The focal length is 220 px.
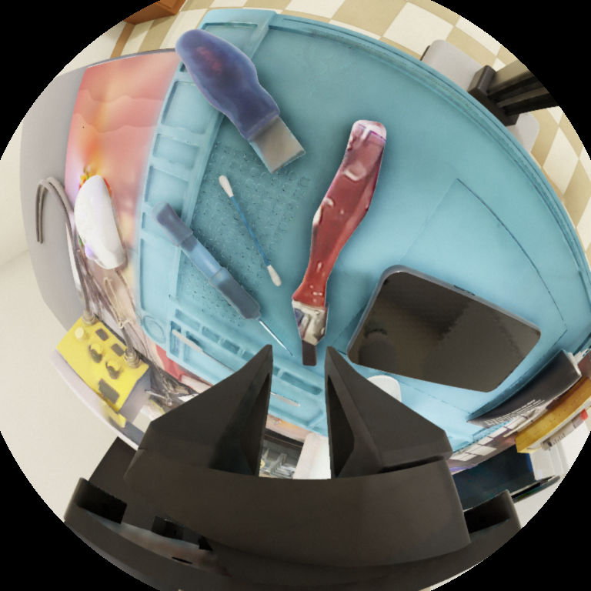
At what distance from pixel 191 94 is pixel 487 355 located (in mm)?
267

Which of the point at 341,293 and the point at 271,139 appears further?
the point at 341,293

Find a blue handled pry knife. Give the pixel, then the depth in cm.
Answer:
[234,75], 6.6 cm

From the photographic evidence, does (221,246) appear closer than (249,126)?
No

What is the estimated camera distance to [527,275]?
0.302ft

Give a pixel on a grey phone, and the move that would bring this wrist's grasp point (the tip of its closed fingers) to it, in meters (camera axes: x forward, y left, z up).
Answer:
[448,348], offset (0.011, -0.102, -0.006)

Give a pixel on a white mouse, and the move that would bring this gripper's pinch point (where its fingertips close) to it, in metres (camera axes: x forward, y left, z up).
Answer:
[95, 242], offset (0.027, 0.181, 0.079)

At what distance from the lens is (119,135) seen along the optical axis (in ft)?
0.361

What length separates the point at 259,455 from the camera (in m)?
0.079

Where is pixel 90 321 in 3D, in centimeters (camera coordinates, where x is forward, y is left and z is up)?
(23.9, 31.4, -3.9)

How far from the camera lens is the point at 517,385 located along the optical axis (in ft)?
0.438

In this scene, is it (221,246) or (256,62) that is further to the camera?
(221,246)

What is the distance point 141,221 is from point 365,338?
18.3 cm

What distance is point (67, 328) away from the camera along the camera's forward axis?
39.1 centimetres

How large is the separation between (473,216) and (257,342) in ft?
0.568

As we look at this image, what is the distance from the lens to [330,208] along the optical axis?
0.334ft

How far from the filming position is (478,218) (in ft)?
0.296

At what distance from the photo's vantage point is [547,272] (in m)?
0.083

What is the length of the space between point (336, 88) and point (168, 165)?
109 mm

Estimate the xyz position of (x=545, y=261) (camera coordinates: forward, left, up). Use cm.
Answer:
(8.1, -16.9, 2.3)

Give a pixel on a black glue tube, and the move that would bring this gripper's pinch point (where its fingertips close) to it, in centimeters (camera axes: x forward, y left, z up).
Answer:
[520,400], offset (0.2, -20.7, -6.7)

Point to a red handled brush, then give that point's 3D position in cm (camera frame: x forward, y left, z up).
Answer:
(359,157), at (8.6, -2.9, 6.3)
